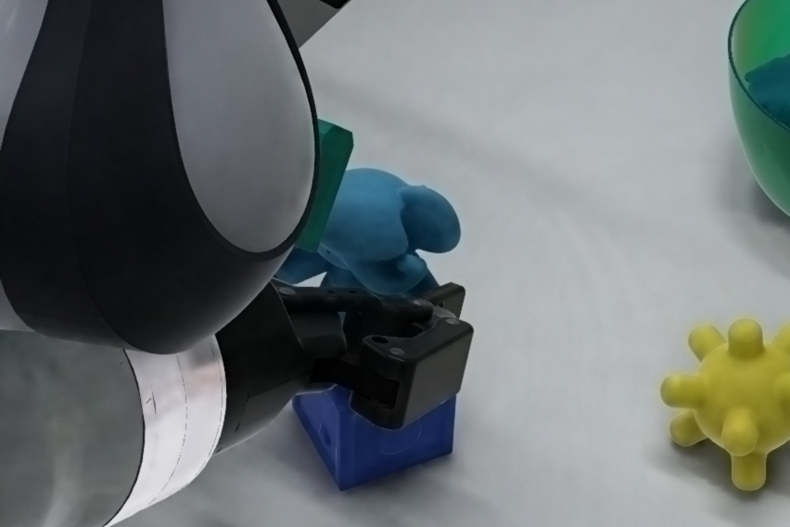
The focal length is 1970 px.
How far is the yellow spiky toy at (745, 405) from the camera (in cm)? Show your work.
Real size ≈ 6.8 cm
Edge pixels: (727, 333), (764, 481)
Size in the image = √((764 - 727)² + (481 - 333)²) = 153 px
Distance from the camera = focal length × real size / size in the image = 1970 × 6.8 / 153 = 87.6 cm
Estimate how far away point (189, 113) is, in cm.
45.9
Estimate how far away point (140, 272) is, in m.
0.46
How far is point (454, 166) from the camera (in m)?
0.98
